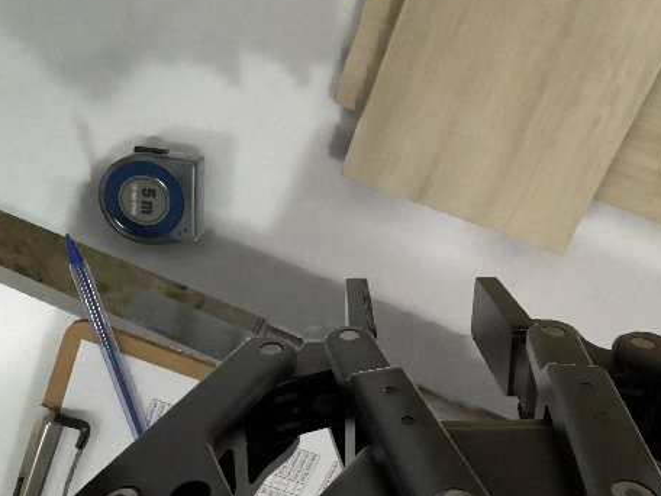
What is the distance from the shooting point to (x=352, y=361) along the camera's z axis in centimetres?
11.2

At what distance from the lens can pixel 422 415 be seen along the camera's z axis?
0.288 ft

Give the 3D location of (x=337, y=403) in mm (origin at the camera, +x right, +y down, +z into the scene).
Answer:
(2, 37, 121)

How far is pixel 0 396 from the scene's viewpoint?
1.134ft

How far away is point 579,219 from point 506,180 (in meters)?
0.061

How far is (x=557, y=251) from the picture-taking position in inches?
14.52

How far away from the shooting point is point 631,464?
0.075 metres

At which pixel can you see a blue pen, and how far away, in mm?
(86,277), 247 mm

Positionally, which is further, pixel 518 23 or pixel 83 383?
pixel 518 23

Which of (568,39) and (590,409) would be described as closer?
(590,409)

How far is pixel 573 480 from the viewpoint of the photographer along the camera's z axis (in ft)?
0.258

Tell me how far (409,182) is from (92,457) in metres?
0.253

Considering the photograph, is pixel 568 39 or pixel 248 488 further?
pixel 568 39

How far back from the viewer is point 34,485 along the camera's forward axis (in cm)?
28.3

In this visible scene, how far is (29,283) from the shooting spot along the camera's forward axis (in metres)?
0.333

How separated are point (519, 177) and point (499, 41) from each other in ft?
0.291

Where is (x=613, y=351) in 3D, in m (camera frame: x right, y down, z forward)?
(0.066, 0.024, 0.120)

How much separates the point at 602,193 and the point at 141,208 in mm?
330
